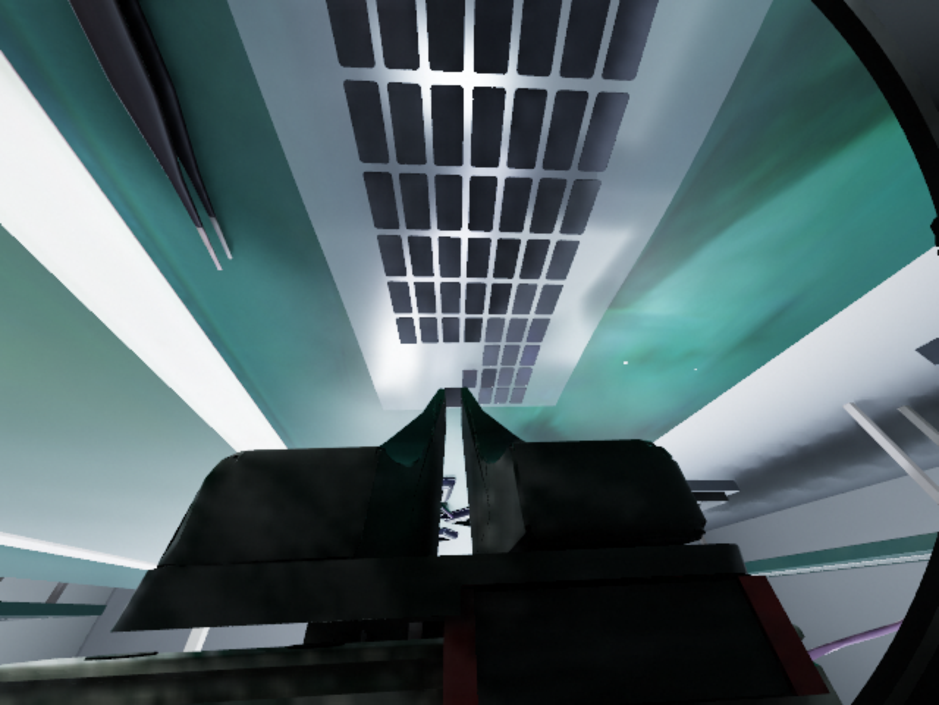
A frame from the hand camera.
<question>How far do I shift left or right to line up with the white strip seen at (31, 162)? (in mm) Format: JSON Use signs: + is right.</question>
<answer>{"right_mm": -118}</answer>
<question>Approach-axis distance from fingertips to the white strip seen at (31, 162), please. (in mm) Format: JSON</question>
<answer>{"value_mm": 20}</answer>
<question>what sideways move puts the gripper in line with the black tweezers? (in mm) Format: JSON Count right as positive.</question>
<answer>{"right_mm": -66}</answer>
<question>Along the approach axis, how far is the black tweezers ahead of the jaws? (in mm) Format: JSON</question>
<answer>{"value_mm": 11}</answer>
